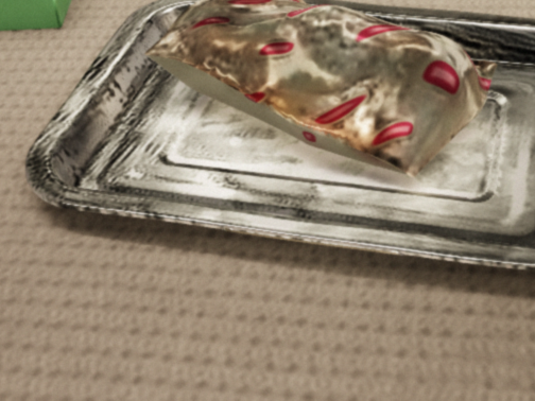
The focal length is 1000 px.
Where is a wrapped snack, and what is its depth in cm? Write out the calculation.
Position in the image: (365, 105)
Endpoints: (181, 12), (465, 126)
Size in the image = √((465 − 181)² + (126 − 12)²) = 306 px
Physical size ≈ 15.0 cm
Depth = focal length × physical size / size in the image = 1000 × 15.0 / 306 = 49.0 cm
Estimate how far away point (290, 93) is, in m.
0.455
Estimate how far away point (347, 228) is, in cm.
40.0
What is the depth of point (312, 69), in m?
0.464
